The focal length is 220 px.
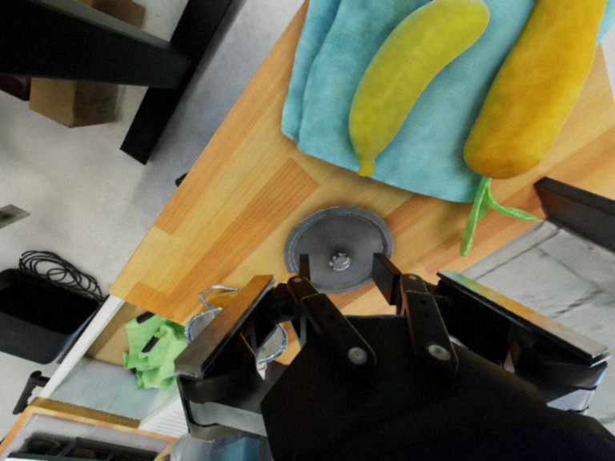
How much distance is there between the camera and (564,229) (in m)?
0.175

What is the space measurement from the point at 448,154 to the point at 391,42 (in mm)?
79

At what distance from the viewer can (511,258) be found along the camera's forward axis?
192 millimetres

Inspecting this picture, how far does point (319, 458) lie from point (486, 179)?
0.526ft

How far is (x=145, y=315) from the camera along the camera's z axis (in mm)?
341

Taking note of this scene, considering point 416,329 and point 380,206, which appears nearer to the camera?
point 416,329

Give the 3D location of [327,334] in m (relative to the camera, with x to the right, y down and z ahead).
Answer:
(0.007, 0.037, 0.076)

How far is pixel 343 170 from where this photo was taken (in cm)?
15.9

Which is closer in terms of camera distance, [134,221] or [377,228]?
[377,228]

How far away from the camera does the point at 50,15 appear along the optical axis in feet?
0.758

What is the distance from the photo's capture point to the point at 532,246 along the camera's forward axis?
0.185 metres

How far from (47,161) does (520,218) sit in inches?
44.03

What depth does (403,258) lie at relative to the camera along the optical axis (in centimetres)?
20.5

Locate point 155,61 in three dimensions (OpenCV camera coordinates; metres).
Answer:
(-0.296, -0.331, 0.421)

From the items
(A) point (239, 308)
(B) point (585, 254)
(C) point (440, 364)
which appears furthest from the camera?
(B) point (585, 254)

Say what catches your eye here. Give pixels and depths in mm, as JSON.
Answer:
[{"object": "yellow banana", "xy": [403, 58], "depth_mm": 95}, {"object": "orange carrot", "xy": [515, 102], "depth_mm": 107}, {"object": "black case", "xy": [62, 313], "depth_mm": 887}]

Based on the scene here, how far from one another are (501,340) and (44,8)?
0.473 metres

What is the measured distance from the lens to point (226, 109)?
2.063 feet
